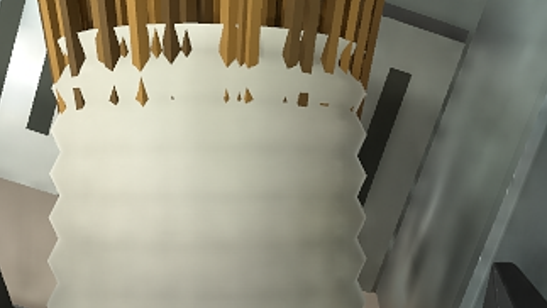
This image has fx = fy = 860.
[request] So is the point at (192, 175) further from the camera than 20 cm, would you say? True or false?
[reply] false
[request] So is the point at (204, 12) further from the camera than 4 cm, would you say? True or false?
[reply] true
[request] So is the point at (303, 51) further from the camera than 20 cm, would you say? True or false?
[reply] false
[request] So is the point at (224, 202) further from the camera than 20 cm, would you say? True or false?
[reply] false
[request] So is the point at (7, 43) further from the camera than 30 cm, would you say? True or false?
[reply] false
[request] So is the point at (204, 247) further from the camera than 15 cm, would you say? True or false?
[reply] false
